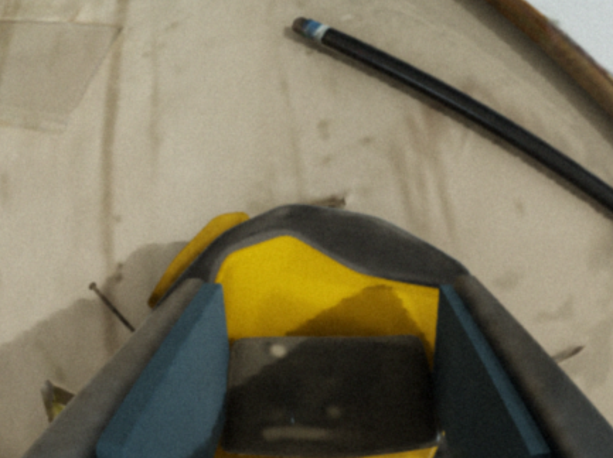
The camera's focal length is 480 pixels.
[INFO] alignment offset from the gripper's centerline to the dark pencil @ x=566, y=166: 79 millimeters right, then 24 millimeters up
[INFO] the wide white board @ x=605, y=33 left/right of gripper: right
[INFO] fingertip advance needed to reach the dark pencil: 77 millimeters
